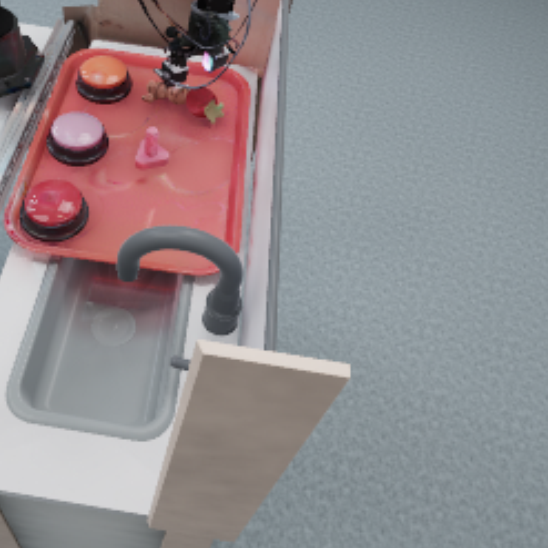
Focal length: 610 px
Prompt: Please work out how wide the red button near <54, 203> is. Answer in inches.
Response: 3.3 inches

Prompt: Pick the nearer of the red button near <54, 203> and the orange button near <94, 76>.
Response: The red button

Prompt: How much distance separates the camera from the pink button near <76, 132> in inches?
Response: 33.2 inches

